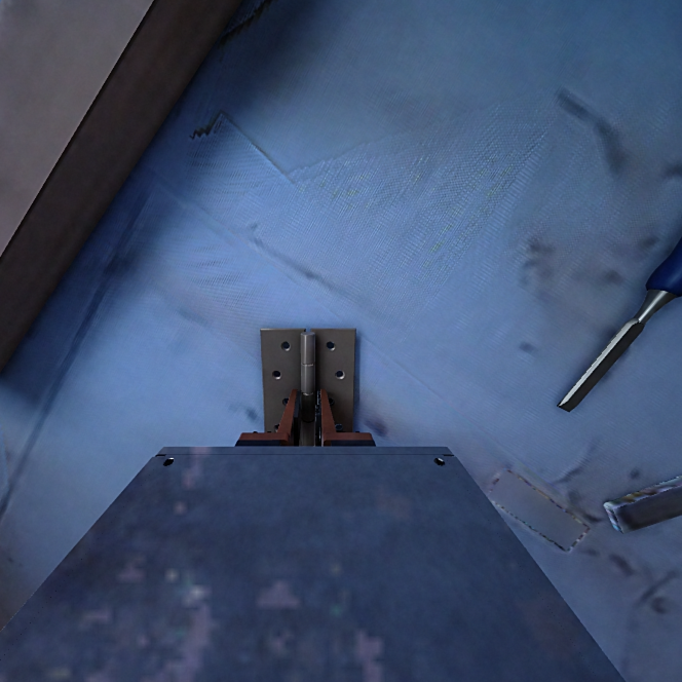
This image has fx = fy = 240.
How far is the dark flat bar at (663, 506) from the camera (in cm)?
22.7
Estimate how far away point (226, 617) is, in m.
0.06
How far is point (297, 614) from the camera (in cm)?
6.2
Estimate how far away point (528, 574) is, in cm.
7.0
